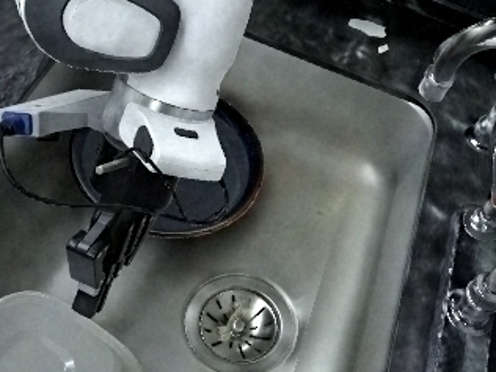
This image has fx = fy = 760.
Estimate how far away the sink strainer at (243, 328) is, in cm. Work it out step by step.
Physical size ≈ 8.2 cm
Edges: (204, 308), (272, 343)
Size in the image = √((272 − 204)² + (343 − 308)²) = 76 px
Depth = focal length × physical size ÷ size in the image = 760 × 8.2 ÷ 76 = 82.0 cm
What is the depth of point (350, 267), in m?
0.868
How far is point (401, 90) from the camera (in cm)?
87.5
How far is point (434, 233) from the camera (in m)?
0.757
